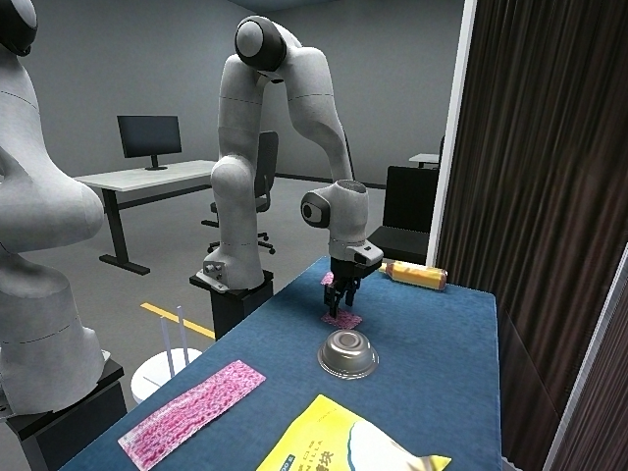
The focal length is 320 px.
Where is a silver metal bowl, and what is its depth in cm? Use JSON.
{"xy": [346, 360], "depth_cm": 66.7}
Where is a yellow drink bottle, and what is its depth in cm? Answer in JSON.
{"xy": [419, 271], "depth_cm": 101.1}
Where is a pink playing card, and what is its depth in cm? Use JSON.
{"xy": [343, 319], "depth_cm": 85.0}
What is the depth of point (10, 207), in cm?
46.5
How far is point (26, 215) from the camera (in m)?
0.472
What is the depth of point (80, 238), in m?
0.532
